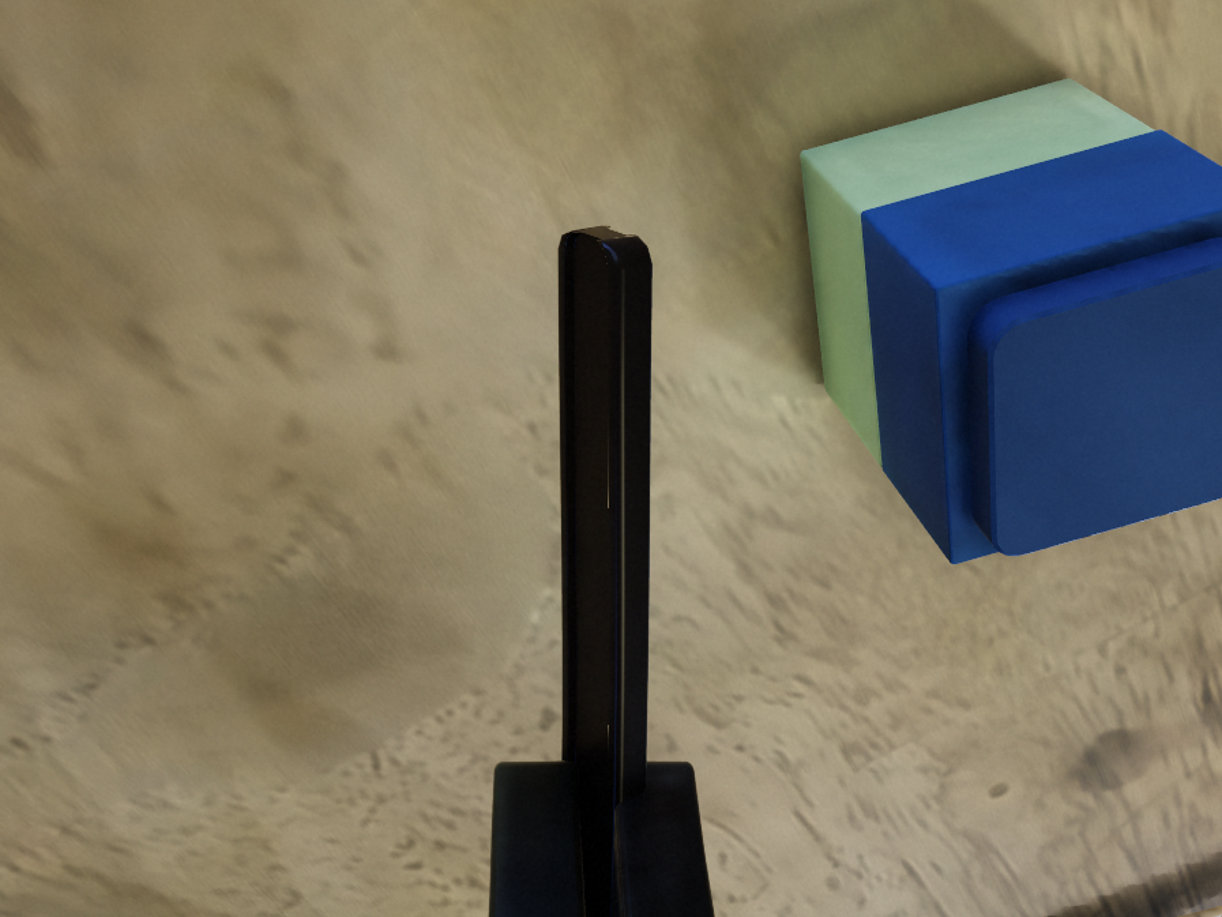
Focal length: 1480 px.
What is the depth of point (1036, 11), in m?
0.161
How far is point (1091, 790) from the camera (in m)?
0.235
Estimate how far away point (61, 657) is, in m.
0.184
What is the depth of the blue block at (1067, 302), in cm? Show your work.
True span: about 3.7 cm
Endpoints: (1030, 164), (1129, 524)
Span in pixels = sqrt((1129 - 1030)^2 + (524 - 164)^2) = 373 px
Distance = focal length * true span / span in pixels = 1480 * 3.7 / 373 = 14.7 cm
